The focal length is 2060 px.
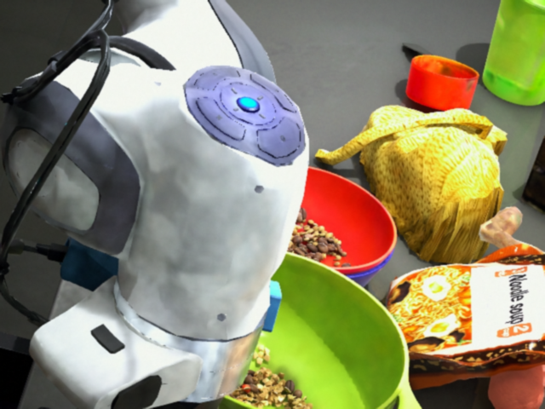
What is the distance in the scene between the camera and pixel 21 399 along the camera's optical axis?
1450 millimetres

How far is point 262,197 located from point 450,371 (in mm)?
480

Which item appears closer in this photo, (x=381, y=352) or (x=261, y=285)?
(x=261, y=285)

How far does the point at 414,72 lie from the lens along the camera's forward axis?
6.247ft

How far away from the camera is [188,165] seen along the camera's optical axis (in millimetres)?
1083

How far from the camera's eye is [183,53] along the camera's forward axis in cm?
118.0

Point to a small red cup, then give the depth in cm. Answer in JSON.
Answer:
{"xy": [425, 76], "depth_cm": 189.3}

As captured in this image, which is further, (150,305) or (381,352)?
(381,352)

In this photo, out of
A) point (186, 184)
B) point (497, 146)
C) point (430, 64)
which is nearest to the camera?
point (186, 184)

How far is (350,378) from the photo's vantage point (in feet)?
4.94

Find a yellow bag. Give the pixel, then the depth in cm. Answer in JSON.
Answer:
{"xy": [450, 166], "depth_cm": 169.7}

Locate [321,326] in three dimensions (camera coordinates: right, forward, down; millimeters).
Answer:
(36, 1526, 90)

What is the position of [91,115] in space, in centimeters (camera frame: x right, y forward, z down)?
(-9.8, 111.8, -4.8)

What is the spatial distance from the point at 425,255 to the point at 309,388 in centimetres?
23.9

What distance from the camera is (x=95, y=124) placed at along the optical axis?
1.11 meters

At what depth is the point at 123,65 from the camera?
3.763ft

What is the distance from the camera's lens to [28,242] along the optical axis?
3155 mm

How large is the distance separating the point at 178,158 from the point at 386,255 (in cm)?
54.5

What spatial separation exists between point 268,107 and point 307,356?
17.96 inches
